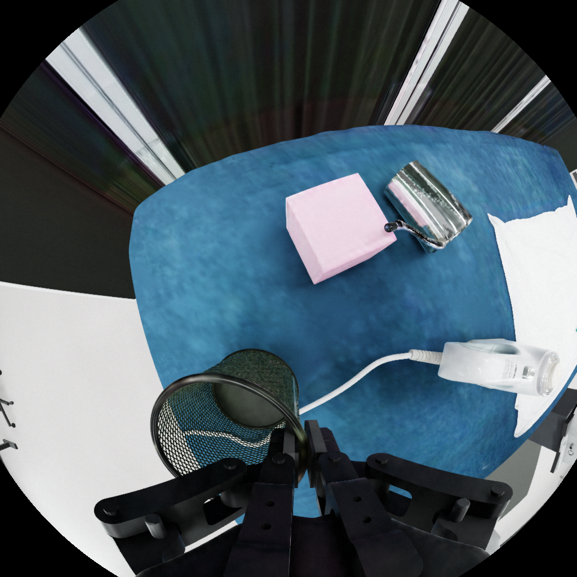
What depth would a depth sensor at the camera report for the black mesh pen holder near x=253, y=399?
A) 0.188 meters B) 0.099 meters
A
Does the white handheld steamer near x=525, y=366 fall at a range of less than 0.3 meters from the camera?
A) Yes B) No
A
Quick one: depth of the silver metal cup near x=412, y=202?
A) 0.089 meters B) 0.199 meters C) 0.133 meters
B
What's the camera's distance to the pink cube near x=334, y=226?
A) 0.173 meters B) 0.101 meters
A
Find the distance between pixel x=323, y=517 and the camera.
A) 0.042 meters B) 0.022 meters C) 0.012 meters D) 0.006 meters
A
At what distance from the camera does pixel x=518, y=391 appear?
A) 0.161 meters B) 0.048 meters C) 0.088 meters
A
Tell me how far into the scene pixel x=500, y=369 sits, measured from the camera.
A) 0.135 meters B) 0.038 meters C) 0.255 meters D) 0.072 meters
A
